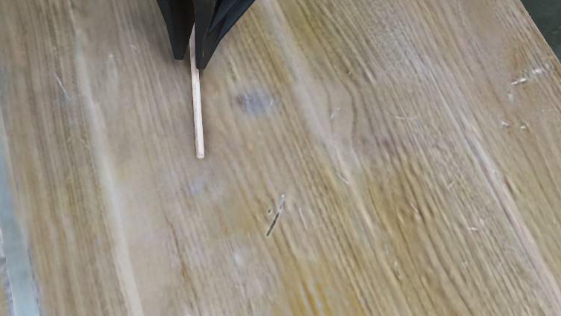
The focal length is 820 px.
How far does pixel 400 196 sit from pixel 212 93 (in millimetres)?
180

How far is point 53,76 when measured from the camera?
2.291ft

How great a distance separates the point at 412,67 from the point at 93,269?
310mm

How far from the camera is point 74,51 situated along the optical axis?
0.713 m

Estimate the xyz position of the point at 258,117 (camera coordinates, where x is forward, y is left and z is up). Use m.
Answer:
(0.670, 0.018, 0.033)

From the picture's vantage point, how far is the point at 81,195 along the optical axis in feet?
2.075

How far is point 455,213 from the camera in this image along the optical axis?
61.7cm

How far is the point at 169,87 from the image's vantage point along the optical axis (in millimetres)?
689

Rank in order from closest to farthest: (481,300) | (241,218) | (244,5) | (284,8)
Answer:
(481,300) → (241,218) → (244,5) → (284,8)

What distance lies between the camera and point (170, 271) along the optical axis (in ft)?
1.952

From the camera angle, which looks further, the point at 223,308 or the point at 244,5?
the point at 244,5

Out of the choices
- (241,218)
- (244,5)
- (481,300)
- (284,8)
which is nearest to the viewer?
(481,300)

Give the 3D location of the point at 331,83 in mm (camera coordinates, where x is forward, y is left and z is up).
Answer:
(687, -43, 62)

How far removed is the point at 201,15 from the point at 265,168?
127 millimetres

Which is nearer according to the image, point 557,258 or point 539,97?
point 557,258

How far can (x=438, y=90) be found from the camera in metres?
0.681

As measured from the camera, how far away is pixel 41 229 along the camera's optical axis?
616 millimetres

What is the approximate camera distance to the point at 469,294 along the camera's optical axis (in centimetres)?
58.0

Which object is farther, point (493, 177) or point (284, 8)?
point (284, 8)

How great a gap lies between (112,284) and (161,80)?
0.621 feet

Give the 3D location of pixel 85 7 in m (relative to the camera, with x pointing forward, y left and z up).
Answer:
(0.742, 0.177, 0.136)

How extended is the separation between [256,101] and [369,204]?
0.132 metres

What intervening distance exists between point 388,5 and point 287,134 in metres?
0.165
